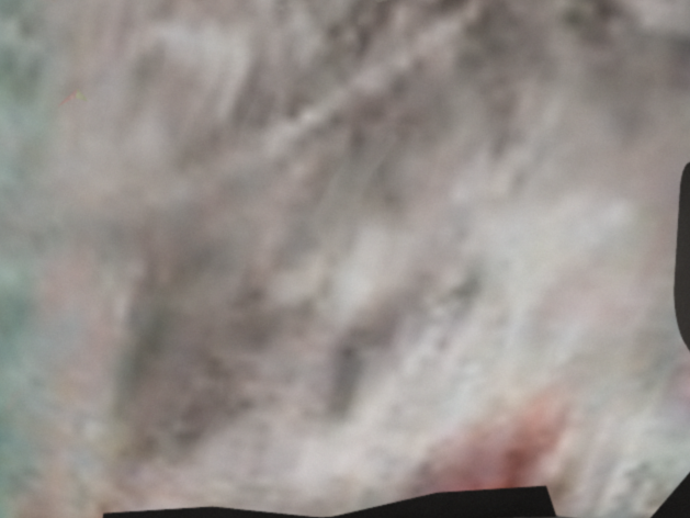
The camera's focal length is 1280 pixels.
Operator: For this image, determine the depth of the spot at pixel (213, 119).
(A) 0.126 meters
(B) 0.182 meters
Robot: (B) 0.182 meters
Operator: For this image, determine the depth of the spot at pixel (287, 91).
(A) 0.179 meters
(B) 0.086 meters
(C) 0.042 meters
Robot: (A) 0.179 meters
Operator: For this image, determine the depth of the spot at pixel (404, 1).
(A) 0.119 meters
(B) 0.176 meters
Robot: (B) 0.176 meters
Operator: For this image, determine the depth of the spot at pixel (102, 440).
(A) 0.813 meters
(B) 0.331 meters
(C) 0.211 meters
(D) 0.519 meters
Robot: (C) 0.211 meters
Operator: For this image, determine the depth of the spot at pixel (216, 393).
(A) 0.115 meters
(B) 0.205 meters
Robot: (B) 0.205 meters
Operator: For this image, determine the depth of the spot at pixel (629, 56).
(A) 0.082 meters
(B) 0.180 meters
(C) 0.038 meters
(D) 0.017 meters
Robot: (B) 0.180 meters
